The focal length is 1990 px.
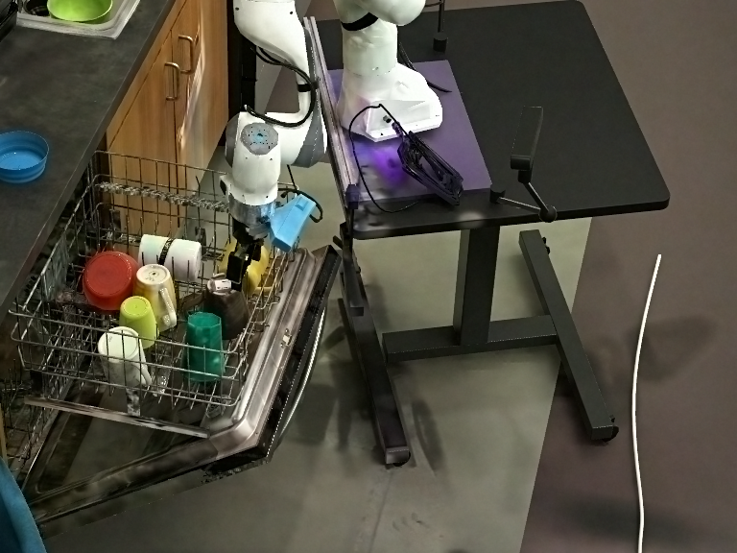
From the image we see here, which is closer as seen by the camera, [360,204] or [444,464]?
[360,204]

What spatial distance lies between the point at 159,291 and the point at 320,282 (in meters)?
0.391

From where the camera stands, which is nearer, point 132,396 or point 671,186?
point 132,396

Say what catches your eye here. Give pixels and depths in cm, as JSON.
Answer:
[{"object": "cabinet door", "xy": [154, 121], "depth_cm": 446.0}, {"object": "dishwasher dish rack", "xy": [160, 367], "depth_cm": 381.6}]

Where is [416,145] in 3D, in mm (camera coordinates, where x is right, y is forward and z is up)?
(96, 4000, 264)

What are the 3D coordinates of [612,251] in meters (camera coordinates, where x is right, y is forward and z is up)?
(0.622, 5.054, 0.065)

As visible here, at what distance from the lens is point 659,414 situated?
462.6 centimetres

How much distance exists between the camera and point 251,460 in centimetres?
374.2

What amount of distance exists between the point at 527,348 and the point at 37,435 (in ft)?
3.993

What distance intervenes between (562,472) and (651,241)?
2.819 feet

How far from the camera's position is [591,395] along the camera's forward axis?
4.568 metres

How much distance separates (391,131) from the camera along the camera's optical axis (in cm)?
409.8

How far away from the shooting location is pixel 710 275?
4.998 metres

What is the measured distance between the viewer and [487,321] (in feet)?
15.206

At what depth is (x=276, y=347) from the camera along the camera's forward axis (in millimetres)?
3906

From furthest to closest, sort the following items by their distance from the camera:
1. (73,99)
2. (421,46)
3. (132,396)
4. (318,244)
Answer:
(318,244)
(421,46)
(73,99)
(132,396)

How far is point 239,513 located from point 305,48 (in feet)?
3.942

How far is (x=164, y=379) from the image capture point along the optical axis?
12.610 feet
